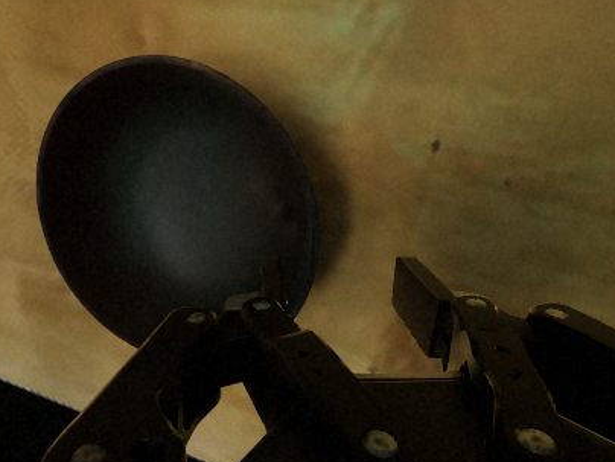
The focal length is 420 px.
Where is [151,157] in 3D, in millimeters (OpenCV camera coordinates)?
(-104, -48, 270)

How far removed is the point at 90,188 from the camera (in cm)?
25.7

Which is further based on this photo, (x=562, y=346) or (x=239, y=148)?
(x=239, y=148)

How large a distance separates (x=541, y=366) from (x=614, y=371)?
0.81 inches

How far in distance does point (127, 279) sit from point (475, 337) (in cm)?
23.5

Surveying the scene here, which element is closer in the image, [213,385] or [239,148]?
[213,385]

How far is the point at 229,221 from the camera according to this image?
0.278m

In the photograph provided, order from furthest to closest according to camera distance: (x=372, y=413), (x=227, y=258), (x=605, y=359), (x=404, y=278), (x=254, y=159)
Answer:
1. (x=227, y=258)
2. (x=254, y=159)
3. (x=404, y=278)
4. (x=605, y=359)
5. (x=372, y=413)

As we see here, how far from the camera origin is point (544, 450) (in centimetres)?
7.1

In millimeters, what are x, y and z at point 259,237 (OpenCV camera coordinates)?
(-33, 4, 273)

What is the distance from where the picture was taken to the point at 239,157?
0.261 meters

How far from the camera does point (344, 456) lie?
69mm

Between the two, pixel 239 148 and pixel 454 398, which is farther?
pixel 239 148

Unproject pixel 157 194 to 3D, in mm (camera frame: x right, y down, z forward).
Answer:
(-105, -25, 280)

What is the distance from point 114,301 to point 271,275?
0.163 metres

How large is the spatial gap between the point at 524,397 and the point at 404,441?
0.095ft

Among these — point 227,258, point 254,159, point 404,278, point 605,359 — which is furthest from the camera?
point 227,258

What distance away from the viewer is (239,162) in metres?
0.262

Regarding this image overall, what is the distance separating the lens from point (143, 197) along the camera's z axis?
0.279 m

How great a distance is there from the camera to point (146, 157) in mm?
269

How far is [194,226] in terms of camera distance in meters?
0.284

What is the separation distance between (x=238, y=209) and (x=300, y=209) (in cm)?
5.0

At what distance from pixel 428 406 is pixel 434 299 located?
0.171 feet
